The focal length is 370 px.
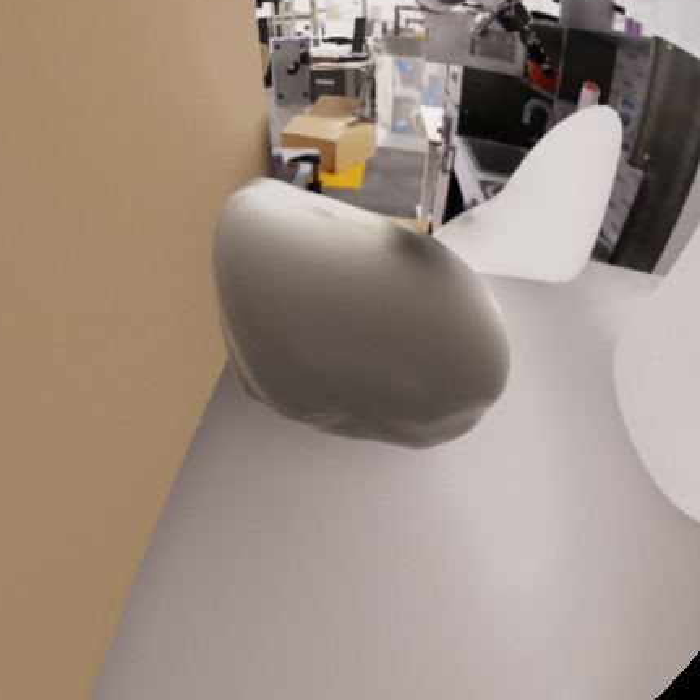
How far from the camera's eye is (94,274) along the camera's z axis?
4.8 centimetres

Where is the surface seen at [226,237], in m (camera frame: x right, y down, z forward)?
(-0.024, -0.022, 0.068)

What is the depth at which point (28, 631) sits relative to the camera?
0.031m

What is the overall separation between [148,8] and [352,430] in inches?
3.88

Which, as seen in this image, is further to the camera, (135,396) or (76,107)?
(135,396)

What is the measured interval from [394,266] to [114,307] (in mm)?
54

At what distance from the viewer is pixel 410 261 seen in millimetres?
74

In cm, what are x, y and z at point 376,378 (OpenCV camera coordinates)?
(0.5, 0.5, 6.8)

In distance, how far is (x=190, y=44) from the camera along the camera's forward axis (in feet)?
0.183

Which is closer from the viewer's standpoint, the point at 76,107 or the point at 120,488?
the point at 76,107

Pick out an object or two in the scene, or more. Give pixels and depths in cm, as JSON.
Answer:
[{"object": "grey pot", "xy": [567, 8], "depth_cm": 40.1}]

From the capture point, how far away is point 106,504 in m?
0.056

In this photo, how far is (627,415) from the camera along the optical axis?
0.098m

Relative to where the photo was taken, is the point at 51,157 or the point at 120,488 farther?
the point at 120,488

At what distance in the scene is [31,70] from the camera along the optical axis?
0.077ft

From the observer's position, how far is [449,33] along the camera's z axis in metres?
0.640

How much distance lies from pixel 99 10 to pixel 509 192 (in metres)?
0.140
